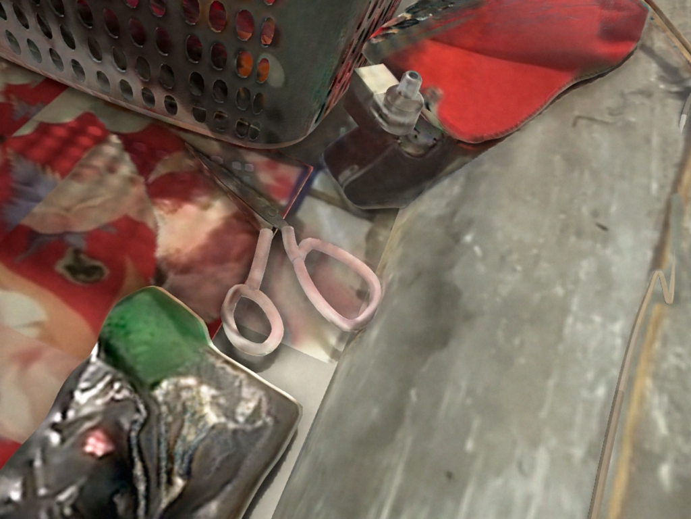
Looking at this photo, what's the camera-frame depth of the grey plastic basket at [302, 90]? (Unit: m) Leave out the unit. 0.363
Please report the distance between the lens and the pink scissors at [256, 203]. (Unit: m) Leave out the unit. 0.376
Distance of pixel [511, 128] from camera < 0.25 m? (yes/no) no
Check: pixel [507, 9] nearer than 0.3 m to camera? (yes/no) no
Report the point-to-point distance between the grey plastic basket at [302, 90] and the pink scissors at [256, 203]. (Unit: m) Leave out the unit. 0.080
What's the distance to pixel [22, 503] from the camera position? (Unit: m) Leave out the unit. 0.245
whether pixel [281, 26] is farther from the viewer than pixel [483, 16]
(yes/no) no
